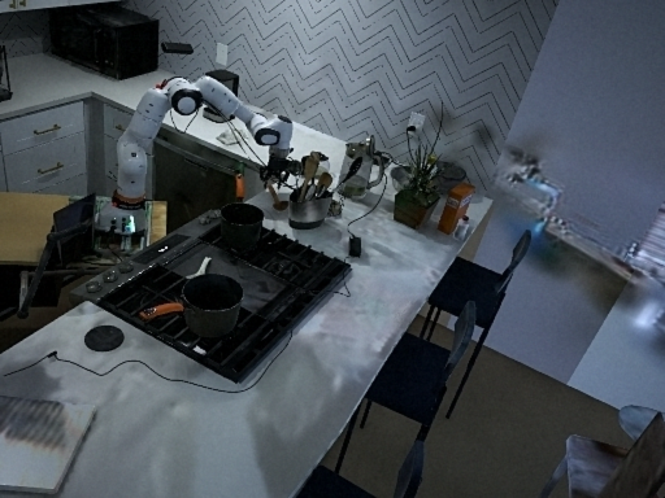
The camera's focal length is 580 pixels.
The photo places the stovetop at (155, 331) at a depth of 1.82 m.
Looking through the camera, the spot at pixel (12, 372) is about 1.60 m away.
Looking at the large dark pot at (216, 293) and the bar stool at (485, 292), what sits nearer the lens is the large dark pot.
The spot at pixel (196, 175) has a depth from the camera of 3.23 m.
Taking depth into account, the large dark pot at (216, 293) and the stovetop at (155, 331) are 0.23 m apart.
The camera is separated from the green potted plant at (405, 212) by 2.67 m.
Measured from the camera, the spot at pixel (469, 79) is 2.91 m away.
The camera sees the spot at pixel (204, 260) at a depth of 2.13 m.
